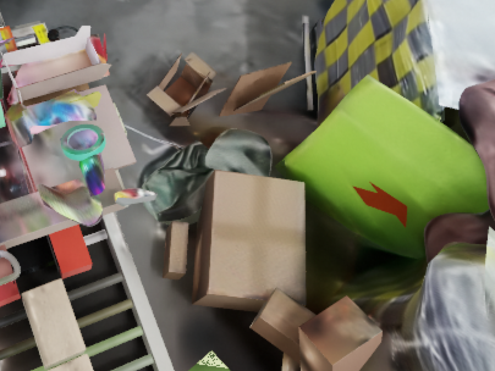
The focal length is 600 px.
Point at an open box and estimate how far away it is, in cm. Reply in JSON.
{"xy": [59, 46], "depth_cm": 158.2}
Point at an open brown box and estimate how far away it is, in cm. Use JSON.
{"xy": [194, 83], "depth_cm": 259.8}
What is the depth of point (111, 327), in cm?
168.1
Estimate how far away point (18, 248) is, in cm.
166.5
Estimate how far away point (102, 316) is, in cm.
162.1
